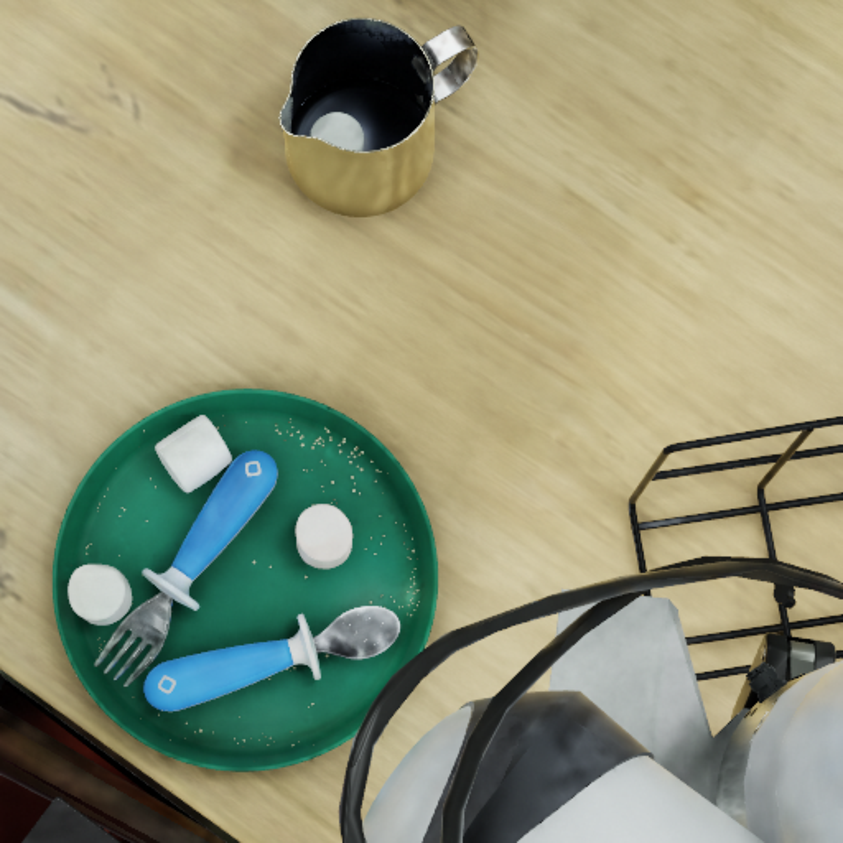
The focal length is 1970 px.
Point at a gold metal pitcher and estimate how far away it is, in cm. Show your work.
Pixel: (386, 175)
Endpoints: (291, 72), (434, 135)
Apparent size = sqrt((434 - 291)^2 + (135 - 72)^2) = 156 px
Actual size: about 7.7 cm
Depth = focal length * actual size / apparent size = 1970 * 7.7 / 156 = 97.2 cm
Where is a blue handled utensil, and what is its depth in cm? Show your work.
Pixel: (237, 669)
Endpoints: (145, 683), (399, 626)
Apparent size = sqrt((399 - 145)^2 + (683 - 626)^2) = 260 px
Actual size: about 12.5 cm
Depth = focal length * actual size / apparent size = 1970 * 12.5 / 260 = 94.7 cm
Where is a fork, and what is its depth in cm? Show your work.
Pixel: (251, 476)
Endpoints: (103, 671), (274, 462)
Apparent size = sqrt((274 - 103)^2 + (671 - 462)^2) = 270 px
Actual size: about 13.0 cm
Depth = focal length * actual size / apparent size = 1970 * 13.0 / 270 = 94.9 cm
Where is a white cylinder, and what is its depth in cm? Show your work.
Pixel: (186, 453)
Endpoints: (168, 471), (220, 437)
Apparent size = sqrt((220 - 168)^2 + (471 - 437)^2) = 62 px
Actual size: about 3.1 cm
Depth = focal length * actual size / apparent size = 1970 * 3.1 / 62 = 98.5 cm
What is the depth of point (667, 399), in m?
1.005
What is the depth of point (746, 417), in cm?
100.5
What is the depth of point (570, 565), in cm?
98.4
